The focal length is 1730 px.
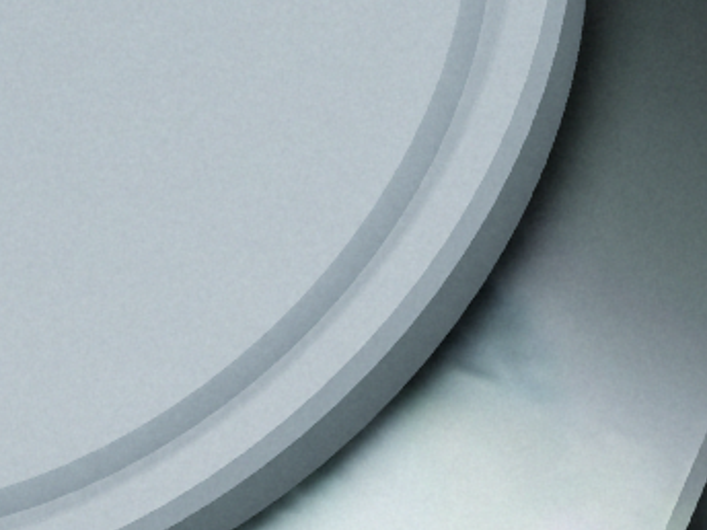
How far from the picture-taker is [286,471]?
32.0 cm

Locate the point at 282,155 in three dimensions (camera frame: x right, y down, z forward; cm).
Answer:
(-1.4, -2.2, 34.2)

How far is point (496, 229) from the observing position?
327 millimetres

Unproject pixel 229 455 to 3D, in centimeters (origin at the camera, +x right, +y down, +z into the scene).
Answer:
(-2.2, 3.4, 31.3)

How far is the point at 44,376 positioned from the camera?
0.34m

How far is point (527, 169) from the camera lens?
33.1cm

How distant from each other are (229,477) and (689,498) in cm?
8.2

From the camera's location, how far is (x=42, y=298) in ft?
1.13

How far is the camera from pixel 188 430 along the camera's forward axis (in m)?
0.33

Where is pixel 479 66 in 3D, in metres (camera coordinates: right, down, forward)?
(0.025, -0.039, 0.342)

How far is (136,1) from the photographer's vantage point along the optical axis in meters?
0.37

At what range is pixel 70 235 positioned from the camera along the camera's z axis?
1.147ft

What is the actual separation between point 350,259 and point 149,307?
4.1cm

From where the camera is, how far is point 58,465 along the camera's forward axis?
1.075 feet
